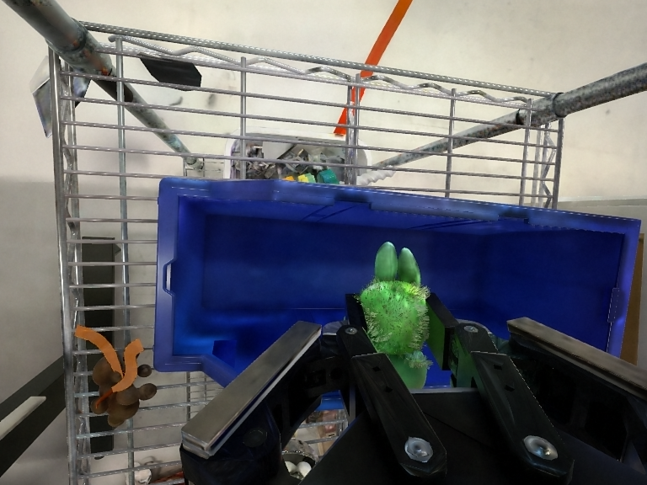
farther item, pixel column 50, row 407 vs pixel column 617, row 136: pixel column 617, row 136
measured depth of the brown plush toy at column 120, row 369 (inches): 10.4
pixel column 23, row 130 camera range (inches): 32.6
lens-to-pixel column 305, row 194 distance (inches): 7.0
